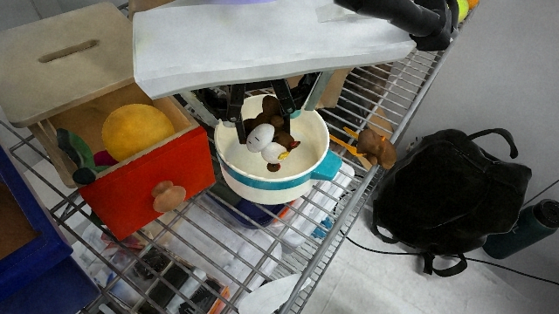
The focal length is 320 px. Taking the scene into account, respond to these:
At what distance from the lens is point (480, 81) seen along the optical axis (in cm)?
84.6

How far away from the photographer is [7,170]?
0.223 meters

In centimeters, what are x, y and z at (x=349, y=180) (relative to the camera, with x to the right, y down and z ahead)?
(19.6, 6.4, 90.2)

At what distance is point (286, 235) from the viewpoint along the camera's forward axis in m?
0.793

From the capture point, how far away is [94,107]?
0.345 m

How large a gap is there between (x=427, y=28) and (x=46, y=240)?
0.240 metres

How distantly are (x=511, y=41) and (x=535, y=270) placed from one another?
817 mm

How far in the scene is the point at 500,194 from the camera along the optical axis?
33.76 inches

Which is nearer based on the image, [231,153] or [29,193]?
[29,193]

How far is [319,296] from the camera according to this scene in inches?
39.85

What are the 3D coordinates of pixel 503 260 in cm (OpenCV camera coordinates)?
(77.3, 35.7, 111.9)

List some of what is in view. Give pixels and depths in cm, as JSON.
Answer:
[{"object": "yellow ball", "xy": [135, 120], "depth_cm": 28.8}, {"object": "brown toy", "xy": [263, 127], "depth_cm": 31.6}]

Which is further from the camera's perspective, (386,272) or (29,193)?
(386,272)

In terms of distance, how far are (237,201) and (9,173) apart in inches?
21.97

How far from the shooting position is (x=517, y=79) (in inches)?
31.35

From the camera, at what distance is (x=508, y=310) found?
101.9 cm

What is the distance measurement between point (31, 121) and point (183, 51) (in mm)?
223

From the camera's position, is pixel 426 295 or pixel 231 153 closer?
pixel 231 153
